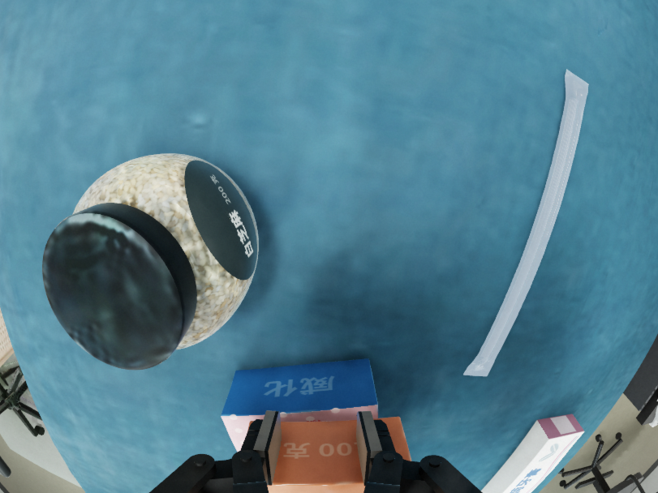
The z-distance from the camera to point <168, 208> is 109 millimeters.
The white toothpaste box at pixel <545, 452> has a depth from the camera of 235 millimeters.
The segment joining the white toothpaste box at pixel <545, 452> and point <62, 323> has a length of 401 millimeters.
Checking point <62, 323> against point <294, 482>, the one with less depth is point <62, 323>.
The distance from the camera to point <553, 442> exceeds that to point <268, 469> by 112 millimeters.
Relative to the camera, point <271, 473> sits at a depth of 120 millimeters.
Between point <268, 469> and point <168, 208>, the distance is 116 millimeters.
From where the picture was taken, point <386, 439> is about 132 millimeters away.
